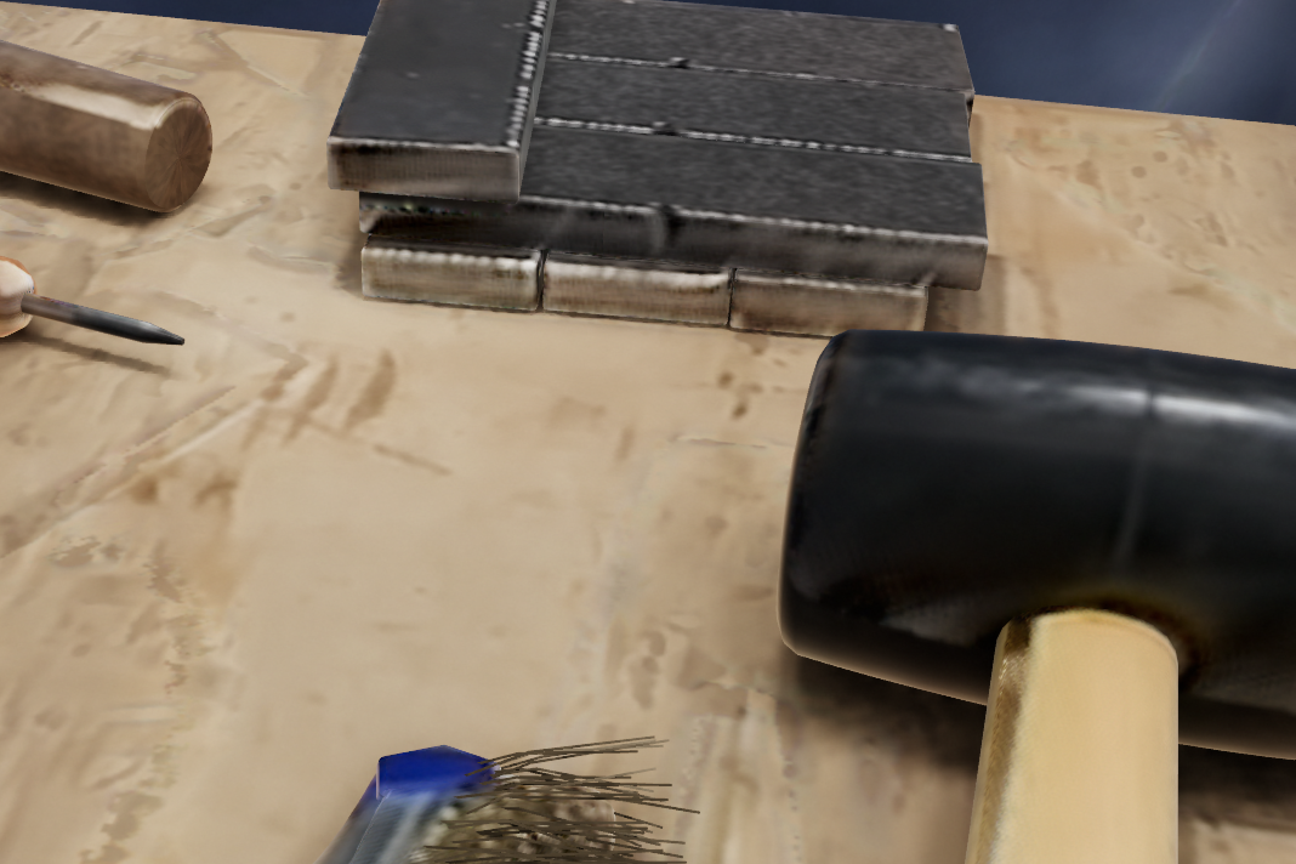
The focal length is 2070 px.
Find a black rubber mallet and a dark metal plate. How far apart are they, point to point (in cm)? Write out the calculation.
Black rubber mallet: at (1144, 591), depth ≈ 31.2 cm
Dark metal plate: at (450, 58), depth ≈ 49.0 cm
Difference across the image ≈ 17.3 cm
Depth difference = 49.0 − 31.2 = 17.8 cm
Distance = √(difference across the image² + depth difference²) = √(17.3² + 17.8²) = 24.8 cm
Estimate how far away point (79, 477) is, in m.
0.407
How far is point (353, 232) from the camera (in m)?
0.496
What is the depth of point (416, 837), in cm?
30.2
